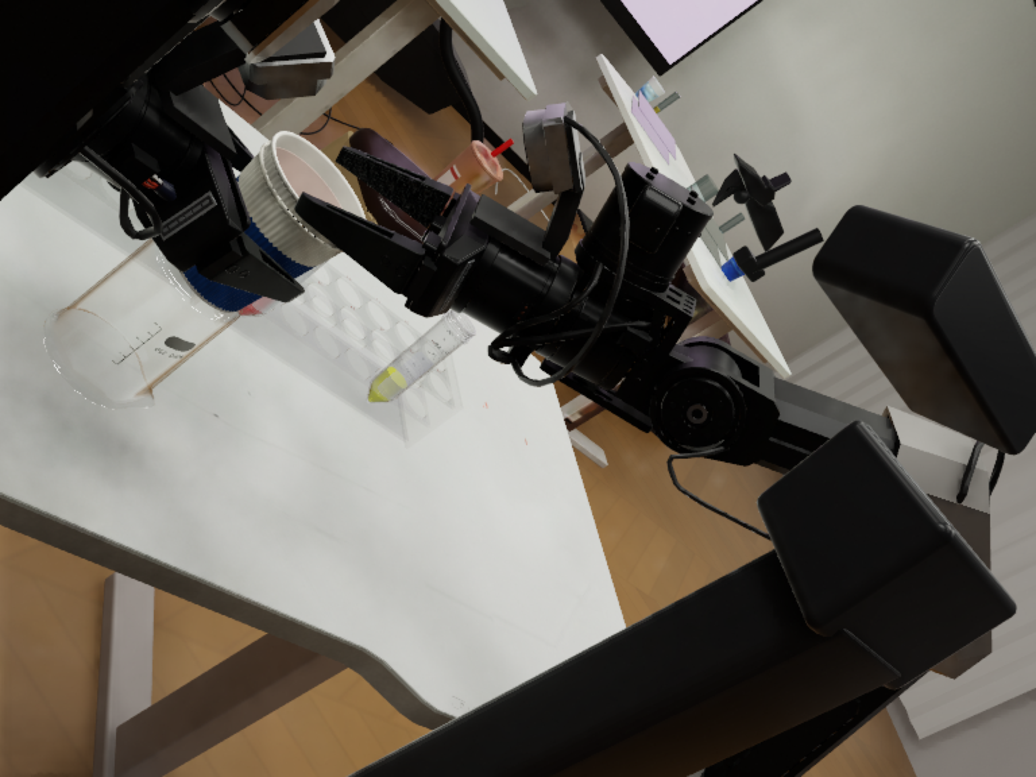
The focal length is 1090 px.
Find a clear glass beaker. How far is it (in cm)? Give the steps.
Location: (150, 329)
Endpoints: (92, 286), (177, 368)
Size in pixels = √((177 - 92)² + (368 - 286)²) = 118 px
Real size ≈ 7.0 cm
Distance = focal length × real size / size in pixels = 1090 × 7.0 / 118 = 64.7 cm
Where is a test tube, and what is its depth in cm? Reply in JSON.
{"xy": [435, 344], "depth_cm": 92.1}
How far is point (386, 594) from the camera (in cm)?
83.0
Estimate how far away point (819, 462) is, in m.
0.400
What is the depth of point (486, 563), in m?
0.992
